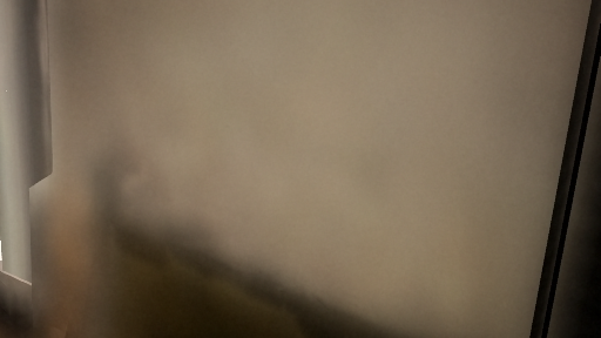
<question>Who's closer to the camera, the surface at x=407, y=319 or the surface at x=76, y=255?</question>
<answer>The surface at x=407, y=319 sits closer.</answer>
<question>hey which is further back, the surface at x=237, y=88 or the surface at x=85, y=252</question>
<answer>I think the surface at x=85, y=252.</answer>
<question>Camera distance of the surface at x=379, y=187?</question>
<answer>About 213 centimetres from the camera.</answer>
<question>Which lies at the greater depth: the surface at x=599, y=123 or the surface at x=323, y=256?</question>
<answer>It would be the surface at x=323, y=256.</answer>
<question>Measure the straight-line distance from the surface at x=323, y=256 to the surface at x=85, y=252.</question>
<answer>The distance is about 56 centimetres.</answer>
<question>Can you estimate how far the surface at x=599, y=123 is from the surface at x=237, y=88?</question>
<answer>Somewhere around 62 centimetres.</answer>
